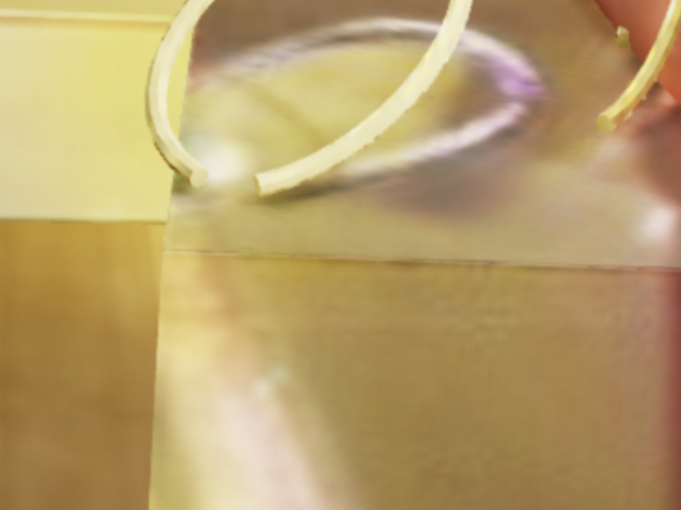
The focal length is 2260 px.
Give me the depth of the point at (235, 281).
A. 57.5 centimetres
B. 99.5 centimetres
A. 57.5 centimetres

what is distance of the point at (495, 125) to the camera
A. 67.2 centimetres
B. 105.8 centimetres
A. 67.2 centimetres

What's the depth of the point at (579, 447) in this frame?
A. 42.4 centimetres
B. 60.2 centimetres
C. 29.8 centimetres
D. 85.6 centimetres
B. 60.2 centimetres

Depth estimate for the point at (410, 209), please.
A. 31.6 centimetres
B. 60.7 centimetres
B. 60.7 centimetres

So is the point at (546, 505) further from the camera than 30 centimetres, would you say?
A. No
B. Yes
B. Yes

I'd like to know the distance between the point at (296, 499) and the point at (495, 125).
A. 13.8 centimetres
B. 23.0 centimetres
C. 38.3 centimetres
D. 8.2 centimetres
A. 13.8 centimetres

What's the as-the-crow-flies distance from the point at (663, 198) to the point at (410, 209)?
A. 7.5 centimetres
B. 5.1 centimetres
A. 7.5 centimetres

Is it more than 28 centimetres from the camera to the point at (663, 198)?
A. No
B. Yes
B. Yes

